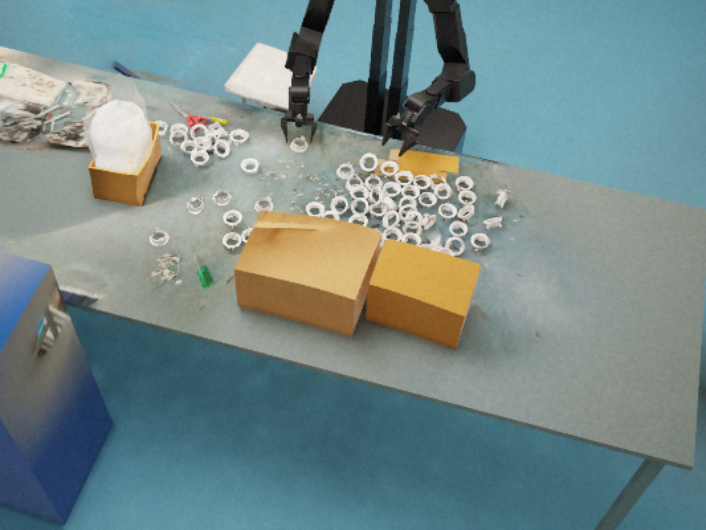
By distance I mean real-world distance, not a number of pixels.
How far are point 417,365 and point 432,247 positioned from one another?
1.411ft

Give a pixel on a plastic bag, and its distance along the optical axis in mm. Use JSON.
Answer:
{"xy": [115, 100], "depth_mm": 2972}

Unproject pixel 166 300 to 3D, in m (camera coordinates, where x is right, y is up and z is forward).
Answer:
(-0.580, -0.109, 2.823)

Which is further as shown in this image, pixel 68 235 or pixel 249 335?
pixel 68 235

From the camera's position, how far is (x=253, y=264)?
8.785ft

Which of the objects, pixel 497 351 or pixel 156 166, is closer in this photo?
pixel 497 351

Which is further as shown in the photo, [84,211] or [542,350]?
[84,211]

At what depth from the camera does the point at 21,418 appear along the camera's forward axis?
260.6 centimetres

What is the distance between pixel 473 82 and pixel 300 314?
114.6 centimetres

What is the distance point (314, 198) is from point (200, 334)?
2.122 ft

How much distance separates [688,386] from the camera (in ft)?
8.96

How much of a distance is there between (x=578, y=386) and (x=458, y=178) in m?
0.84

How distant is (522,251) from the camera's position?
9.855ft

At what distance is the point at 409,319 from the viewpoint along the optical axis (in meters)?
2.74

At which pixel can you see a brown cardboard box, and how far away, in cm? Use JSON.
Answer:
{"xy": [307, 266], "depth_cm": 267.9}

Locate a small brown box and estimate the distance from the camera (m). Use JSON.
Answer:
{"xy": [424, 277], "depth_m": 2.682}

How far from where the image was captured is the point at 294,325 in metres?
2.79

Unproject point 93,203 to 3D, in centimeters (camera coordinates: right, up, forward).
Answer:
(-86.9, 20.6, 303.8)

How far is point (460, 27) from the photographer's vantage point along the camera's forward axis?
3181 millimetres

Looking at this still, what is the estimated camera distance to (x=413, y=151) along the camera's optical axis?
127.64 inches
